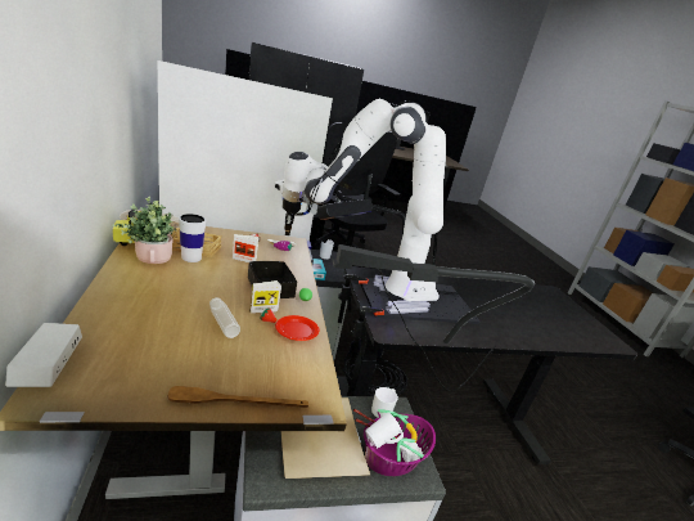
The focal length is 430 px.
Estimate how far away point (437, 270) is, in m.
1.086
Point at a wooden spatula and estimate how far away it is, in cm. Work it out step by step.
Position in the image: (176, 393)
Edges: (168, 393), (308, 404)
Size in pixels = √((308 - 168)² + (404 - 393)²) = 140 px
Real size ≈ 33.0 cm
Distance from the camera = focal length · real size / size in pixels = 430 · 33.0 / 140 = 101.4 cm
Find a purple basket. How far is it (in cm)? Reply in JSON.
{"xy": [388, 454], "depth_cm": 126.3}
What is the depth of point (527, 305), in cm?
202.8
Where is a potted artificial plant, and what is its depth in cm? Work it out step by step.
Position in the image: (148, 225)
Edges: (128, 241), (171, 213)
Size in pixels = √((171 - 128)² + (241 - 213)²) = 51 px
Real size ≈ 17.3 cm
Distance from the camera = focal length · real size / size in pixels = 430 · 17.3 / 51 = 145.9 cm
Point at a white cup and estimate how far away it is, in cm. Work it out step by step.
Position in the image: (382, 434)
Edges: (371, 442), (397, 423)
Size in pixels = √((397 - 371)² + (442 - 423)²) = 32 px
Real size ≈ 8.9 cm
Distance from the camera = focal length · real size / size in pixels = 430 · 8.9 / 32 = 119.6 cm
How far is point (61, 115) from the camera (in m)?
1.140
